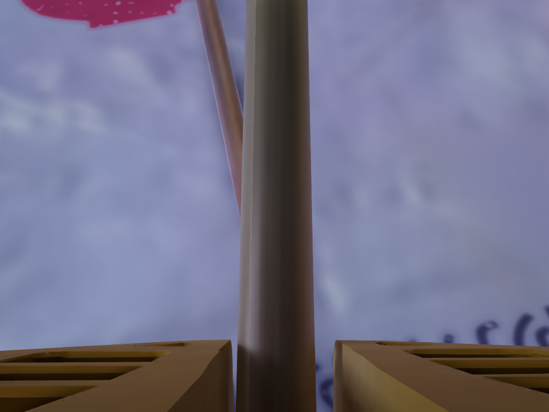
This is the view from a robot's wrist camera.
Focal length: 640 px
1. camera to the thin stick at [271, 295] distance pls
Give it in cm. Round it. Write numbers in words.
seven centimetres
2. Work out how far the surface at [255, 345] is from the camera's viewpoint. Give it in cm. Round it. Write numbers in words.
six centimetres
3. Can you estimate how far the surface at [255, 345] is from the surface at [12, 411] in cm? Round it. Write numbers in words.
four centimetres
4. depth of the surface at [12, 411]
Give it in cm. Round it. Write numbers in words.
three centimetres
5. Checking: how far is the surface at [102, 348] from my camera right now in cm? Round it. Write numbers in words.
six centimetres
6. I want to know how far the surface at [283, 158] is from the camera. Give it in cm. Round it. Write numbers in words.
seven centimetres
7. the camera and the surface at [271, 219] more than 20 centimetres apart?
no
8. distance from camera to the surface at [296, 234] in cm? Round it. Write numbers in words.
seven centimetres
